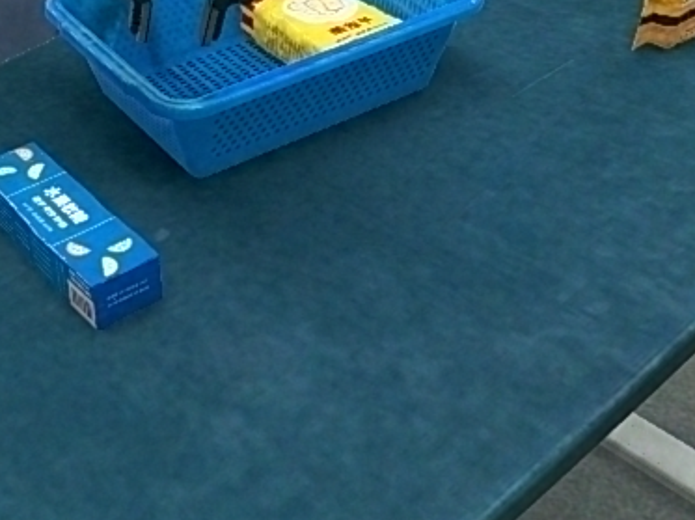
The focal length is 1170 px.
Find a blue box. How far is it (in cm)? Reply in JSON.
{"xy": [75, 235], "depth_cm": 90.7}
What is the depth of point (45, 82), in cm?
119.0
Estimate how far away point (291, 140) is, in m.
1.066
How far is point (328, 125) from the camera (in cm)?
108.3
